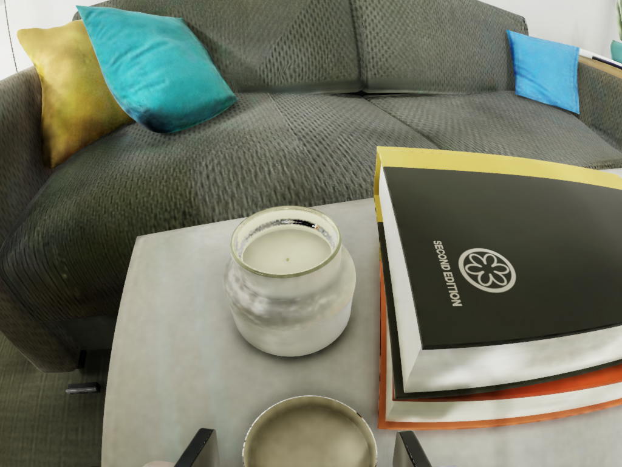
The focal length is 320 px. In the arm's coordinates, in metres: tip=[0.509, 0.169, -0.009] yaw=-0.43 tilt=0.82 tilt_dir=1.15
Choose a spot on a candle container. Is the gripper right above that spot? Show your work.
Candle container: pixel (293, 309)
Going straight down, the gripper lands at: (307, 450)
Gap right in the image ≈ -0.006 m
Gap up in the image ≈ 0.061 m
Image right, in the arm's axes = (cos(yaw), sin(yaw)) = (cos(-0.43), sin(-0.43)) = (0.909, -0.417)
Image up, in the arm's axes = (-sin(yaw), cos(yaw)) = (0.417, 0.909)
Move = gap right × image right + gap up × image up = -0.006 × (0.909, -0.417) + 0.061 × (0.417, 0.909) = (0.020, 0.058) m
Goal = tip + move = (0.509, 0.169) + (0.020, 0.058) = (0.529, 0.227) m
Distance to move = √(0.020² + 0.058²) = 0.061 m
Lined up (within 0.02 m)? 0.061 ≥ 0.02, so no
